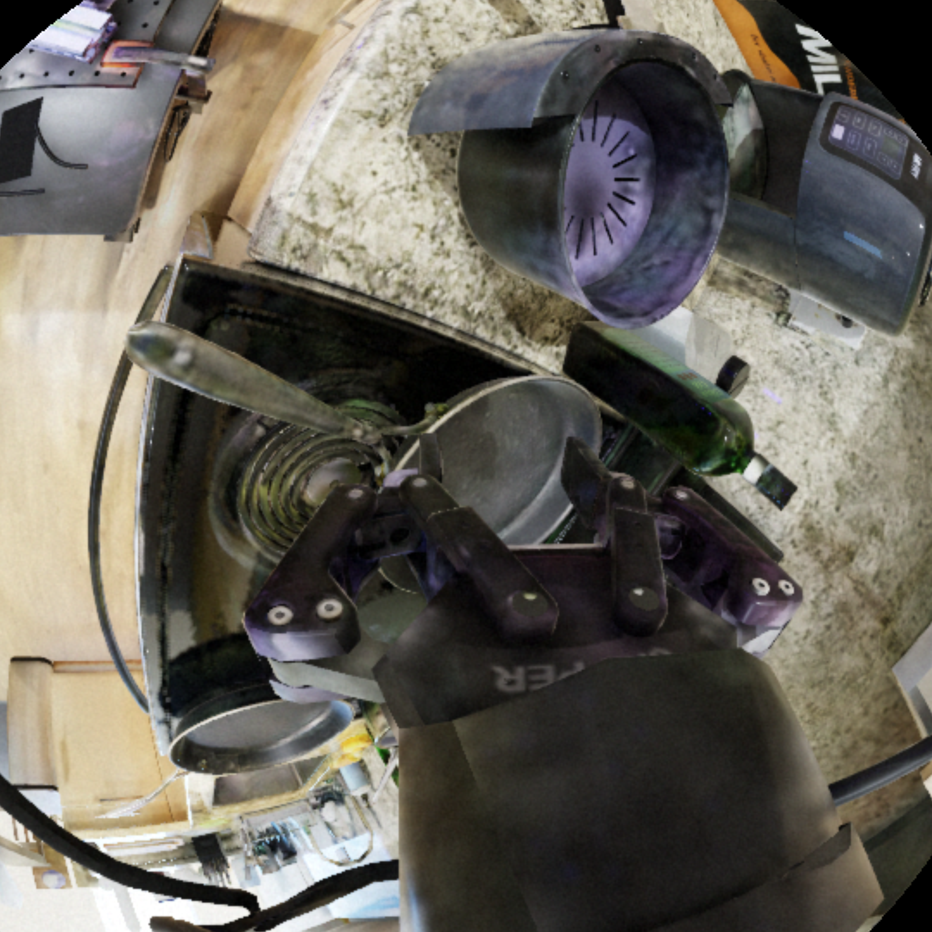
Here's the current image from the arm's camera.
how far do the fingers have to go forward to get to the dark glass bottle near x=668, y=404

Roughly 7.9 inches.

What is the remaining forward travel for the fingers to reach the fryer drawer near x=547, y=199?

Around 4.5 inches forward.

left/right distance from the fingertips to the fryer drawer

1.7 inches to the right or so.

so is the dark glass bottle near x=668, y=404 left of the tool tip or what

no

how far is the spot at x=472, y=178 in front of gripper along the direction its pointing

It's 7.3 inches.

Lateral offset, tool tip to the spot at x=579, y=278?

Maybe 4.4 inches to the right.

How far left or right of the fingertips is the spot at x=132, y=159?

11.3 inches to the left to line up with the spot at x=132, y=159.

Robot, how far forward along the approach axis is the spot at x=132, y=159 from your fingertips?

Close to 7.7 inches.

